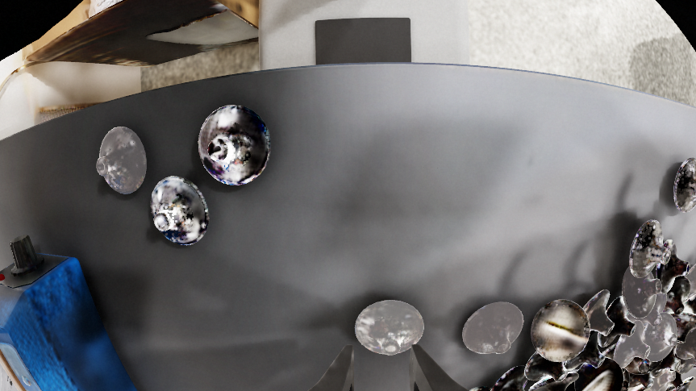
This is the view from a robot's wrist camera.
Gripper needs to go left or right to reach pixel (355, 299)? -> left
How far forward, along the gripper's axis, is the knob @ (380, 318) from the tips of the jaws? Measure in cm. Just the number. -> 1.5
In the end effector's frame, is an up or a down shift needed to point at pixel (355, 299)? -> up
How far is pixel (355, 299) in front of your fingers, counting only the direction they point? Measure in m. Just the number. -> 0.024
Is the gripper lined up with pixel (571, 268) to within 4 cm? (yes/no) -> no
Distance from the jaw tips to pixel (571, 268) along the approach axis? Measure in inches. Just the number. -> 0.9
